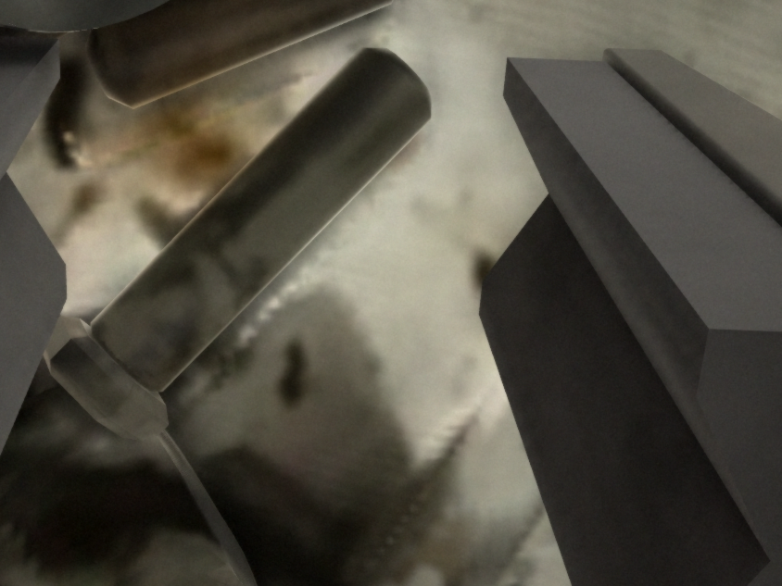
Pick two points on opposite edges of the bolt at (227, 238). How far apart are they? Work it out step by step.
Actual size: about 4.2 cm
Edge pixels: (82, 407), (390, 50)
Apparent size = sqrt((390 - 82)^2 + (407 - 50)^2) = 472 px
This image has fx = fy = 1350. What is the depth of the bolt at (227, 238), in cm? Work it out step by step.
Distance from the camera = focal length * actual size / apparent size = 1350 * 4.2 / 472 = 12.0 cm
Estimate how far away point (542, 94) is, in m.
0.091
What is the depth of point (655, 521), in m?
0.068
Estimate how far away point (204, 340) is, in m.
0.125
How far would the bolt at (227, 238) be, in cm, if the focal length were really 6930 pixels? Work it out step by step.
Distance from the camera = focal length * actual size / apparent size = 6930 * 4.2 / 472 = 61.7 cm
